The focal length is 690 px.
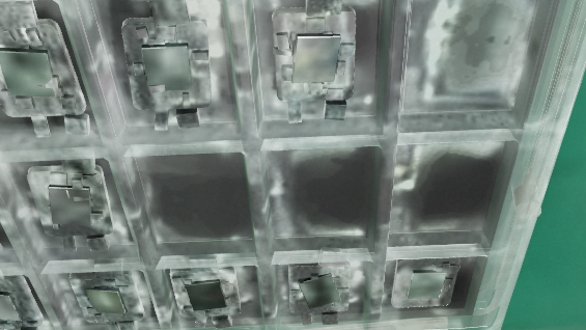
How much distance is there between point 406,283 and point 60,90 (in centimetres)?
18.2

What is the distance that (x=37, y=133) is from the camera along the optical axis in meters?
0.26

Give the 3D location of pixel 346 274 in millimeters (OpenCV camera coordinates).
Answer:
(25, 51, 323)

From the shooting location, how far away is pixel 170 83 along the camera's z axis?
24.1cm

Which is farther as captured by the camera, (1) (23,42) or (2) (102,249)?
(2) (102,249)

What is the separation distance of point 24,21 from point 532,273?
11.60 inches

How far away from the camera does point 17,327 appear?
34.2 centimetres

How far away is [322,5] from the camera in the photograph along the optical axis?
0.732 ft

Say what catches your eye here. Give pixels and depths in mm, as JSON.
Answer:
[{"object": "electronic module", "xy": [70, 213], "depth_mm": 283}]

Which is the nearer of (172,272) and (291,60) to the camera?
(291,60)

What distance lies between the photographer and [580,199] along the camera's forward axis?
0.35 m

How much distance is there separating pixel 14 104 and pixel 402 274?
18.5 centimetres

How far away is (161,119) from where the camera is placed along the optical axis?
0.26 metres

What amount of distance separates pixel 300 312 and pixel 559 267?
15.0 cm

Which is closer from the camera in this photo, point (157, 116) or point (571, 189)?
point (157, 116)

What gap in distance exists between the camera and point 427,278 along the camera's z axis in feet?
1.06

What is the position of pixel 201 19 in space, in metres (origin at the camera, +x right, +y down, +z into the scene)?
(-0.030, -0.048, 0.227)

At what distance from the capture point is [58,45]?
0.23m
